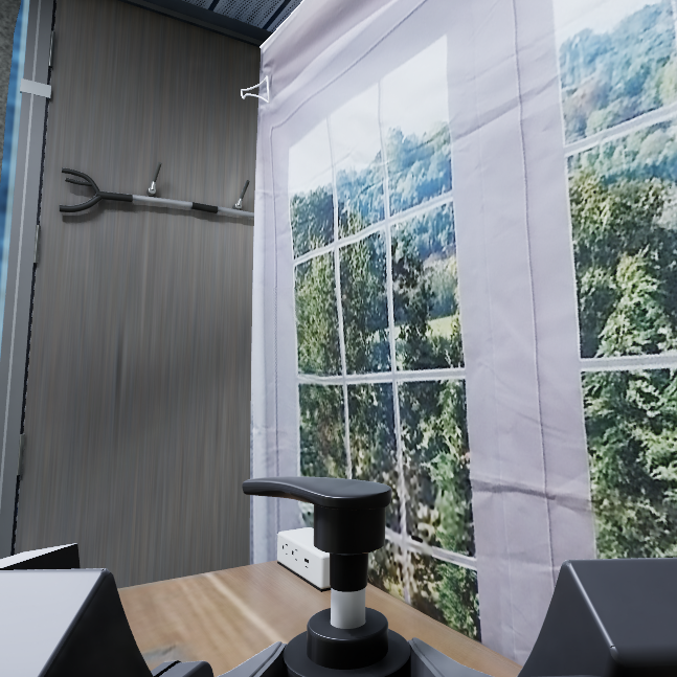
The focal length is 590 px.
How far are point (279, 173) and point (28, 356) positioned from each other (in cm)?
123.6

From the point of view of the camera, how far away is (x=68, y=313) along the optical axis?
1.922 m

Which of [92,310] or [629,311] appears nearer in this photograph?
[629,311]

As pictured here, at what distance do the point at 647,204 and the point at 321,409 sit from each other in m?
0.568

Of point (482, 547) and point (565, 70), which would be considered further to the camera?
point (482, 547)

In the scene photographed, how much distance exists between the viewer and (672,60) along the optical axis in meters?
0.438

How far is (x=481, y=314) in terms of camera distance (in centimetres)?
61.6

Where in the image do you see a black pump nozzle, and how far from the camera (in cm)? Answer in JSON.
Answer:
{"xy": [333, 645], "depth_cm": 13.3}

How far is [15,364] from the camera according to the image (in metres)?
1.841

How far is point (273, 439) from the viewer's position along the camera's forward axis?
99.0cm

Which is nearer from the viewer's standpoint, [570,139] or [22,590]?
[22,590]

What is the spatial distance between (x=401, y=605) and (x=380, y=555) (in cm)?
6.8

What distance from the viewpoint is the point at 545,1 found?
54.2 centimetres

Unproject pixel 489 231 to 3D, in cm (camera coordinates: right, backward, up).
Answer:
(16.0, -60.7, 11.3)

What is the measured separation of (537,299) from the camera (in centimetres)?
55.2

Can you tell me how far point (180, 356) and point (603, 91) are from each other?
70.02 inches

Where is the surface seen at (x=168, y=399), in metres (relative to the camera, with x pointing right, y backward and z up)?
(-0.551, -2.055, -0.196)

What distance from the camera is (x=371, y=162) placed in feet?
2.586
